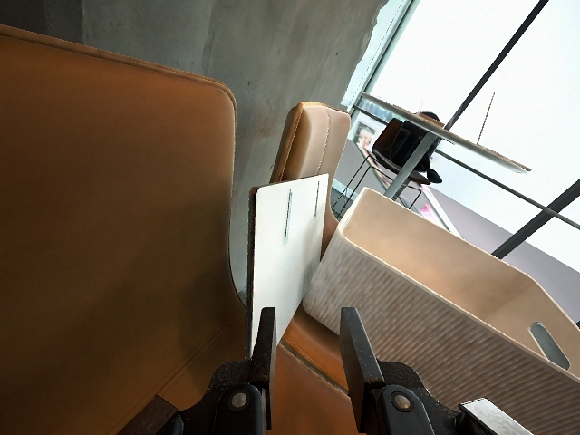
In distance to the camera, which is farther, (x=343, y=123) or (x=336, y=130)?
(x=343, y=123)

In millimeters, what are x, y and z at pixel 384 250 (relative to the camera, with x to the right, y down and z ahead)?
(229, 80, 578)

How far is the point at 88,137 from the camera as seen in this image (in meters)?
0.107

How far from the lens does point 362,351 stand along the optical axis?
0.264 ft

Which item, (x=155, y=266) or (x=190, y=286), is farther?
(x=190, y=286)

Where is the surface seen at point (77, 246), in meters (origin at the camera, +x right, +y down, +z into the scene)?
(-0.108, 0.014, 0.121)

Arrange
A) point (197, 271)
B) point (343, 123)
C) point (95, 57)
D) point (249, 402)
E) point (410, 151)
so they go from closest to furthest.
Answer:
point (249, 402) → point (95, 57) → point (197, 271) → point (343, 123) → point (410, 151)

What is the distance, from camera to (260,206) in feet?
0.628

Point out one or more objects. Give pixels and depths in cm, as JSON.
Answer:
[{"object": "round table", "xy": [497, 159], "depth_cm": 89.9}, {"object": "leather stool", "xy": [378, 155], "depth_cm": 172.6}]

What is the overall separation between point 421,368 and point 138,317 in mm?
353

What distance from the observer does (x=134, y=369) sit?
0.197m

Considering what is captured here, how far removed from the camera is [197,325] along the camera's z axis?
0.808 feet

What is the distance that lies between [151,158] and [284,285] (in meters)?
0.199

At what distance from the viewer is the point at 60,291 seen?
0.125 meters

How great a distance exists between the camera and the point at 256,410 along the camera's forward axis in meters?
0.060

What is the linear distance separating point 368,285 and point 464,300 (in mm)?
382

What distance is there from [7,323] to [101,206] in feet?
0.216

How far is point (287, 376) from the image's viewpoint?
0.949 ft
